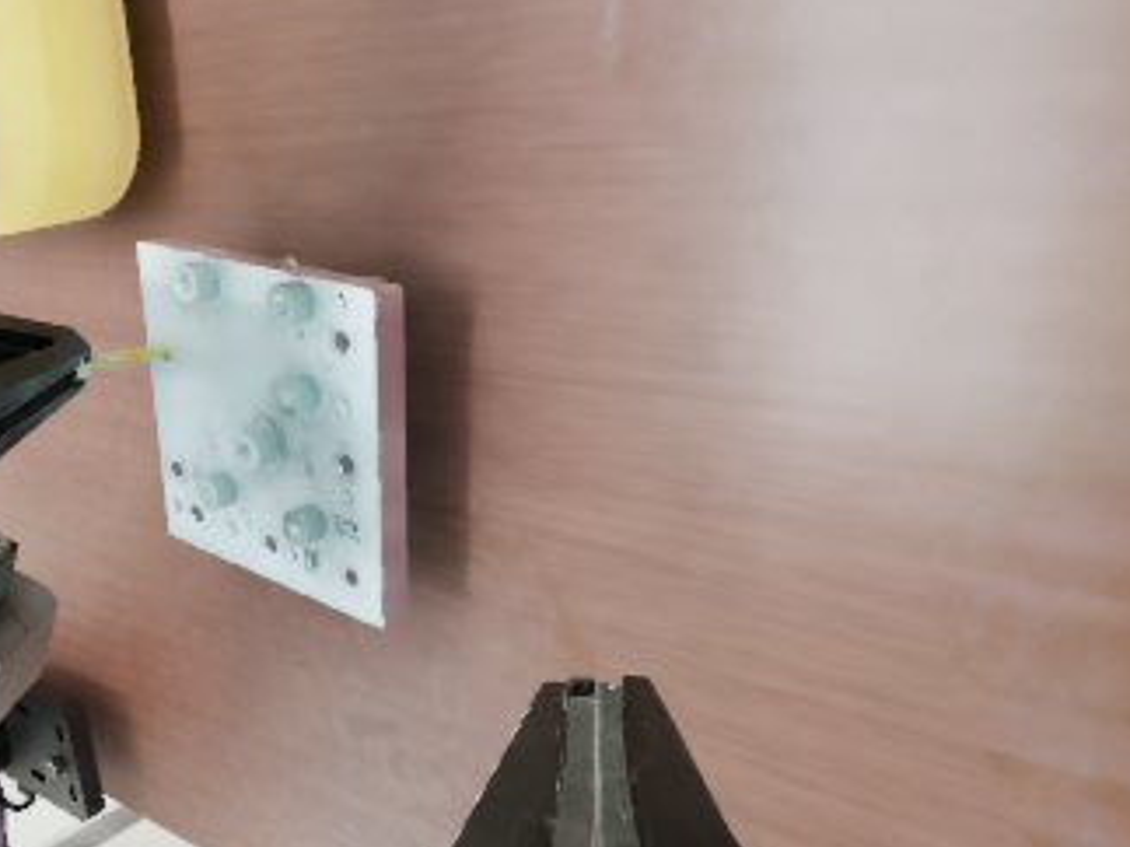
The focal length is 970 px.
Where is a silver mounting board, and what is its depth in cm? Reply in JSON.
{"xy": [229, 369], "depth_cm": 32.0}
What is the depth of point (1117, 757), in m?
0.230
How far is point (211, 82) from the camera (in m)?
0.338
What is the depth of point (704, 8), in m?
0.235
